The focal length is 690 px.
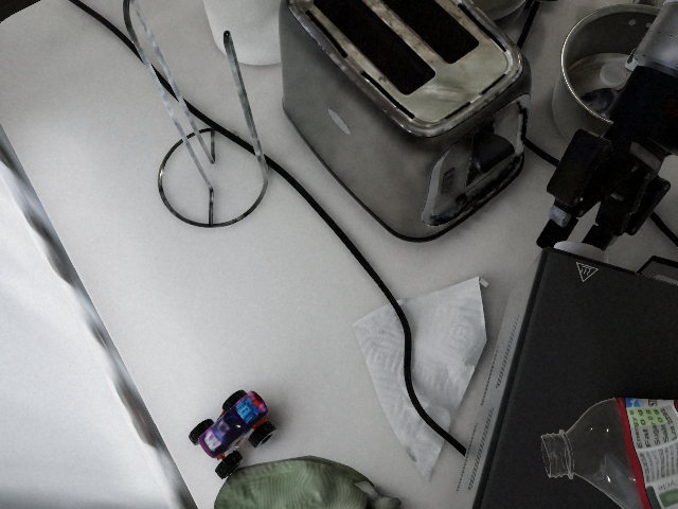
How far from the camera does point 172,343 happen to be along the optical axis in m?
0.699

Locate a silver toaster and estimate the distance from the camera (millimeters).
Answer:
(441,80), 586 millimeters

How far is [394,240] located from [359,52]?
0.681 feet

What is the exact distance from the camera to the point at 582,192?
563 millimetres

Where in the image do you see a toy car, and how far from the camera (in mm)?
(234,420), 622 mm

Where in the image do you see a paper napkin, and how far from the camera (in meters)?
(451, 357), 0.672 meters

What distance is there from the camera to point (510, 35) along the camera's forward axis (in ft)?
2.675

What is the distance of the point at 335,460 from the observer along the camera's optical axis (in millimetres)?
647

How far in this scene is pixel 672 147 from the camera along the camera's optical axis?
1.844ft

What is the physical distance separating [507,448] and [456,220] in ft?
0.987

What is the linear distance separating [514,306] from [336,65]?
257 millimetres

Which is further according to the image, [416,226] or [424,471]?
[416,226]

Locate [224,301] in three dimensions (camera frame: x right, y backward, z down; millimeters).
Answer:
(-119, -712, 49)

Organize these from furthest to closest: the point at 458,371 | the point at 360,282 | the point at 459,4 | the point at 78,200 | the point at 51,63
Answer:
the point at 51,63
the point at 78,200
the point at 360,282
the point at 458,371
the point at 459,4

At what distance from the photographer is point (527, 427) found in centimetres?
45.1

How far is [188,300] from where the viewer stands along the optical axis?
0.715 metres

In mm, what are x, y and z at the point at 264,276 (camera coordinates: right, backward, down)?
(-78, -720, 23)

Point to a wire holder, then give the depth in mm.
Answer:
(231, 53), 557 mm

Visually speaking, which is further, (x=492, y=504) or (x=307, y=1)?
(x=307, y=1)

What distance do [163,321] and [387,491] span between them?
0.279m

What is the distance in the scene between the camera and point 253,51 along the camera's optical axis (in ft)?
2.615
